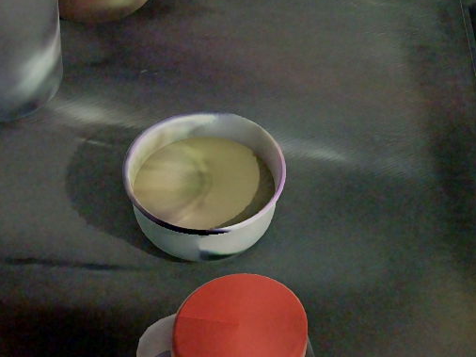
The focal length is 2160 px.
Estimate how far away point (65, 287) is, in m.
1.526
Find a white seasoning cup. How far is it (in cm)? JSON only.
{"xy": [182, 198], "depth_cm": 153.6}
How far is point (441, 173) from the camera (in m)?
1.610
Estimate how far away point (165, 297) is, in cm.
152.3
